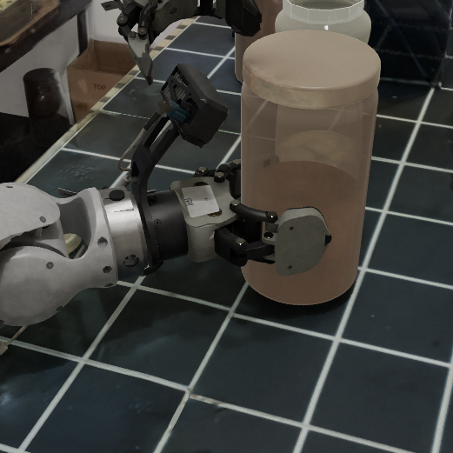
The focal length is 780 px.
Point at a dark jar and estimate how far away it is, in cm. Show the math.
Location: (49, 106)
Edges: (27, 110), (65, 102)
Apparent span = √((65 − 27)² + (110 − 102)²) = 39 px
Real span ≈ 12.0 cm
Depth = focal length × real span ÷ apparent span = 780 × 12.0 ÷ 39 = 240.0 cm
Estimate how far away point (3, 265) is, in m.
0.564
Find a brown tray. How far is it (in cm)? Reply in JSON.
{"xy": [42, 10], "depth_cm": 216.2}
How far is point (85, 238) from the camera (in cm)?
66.6
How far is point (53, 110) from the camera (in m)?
2.473
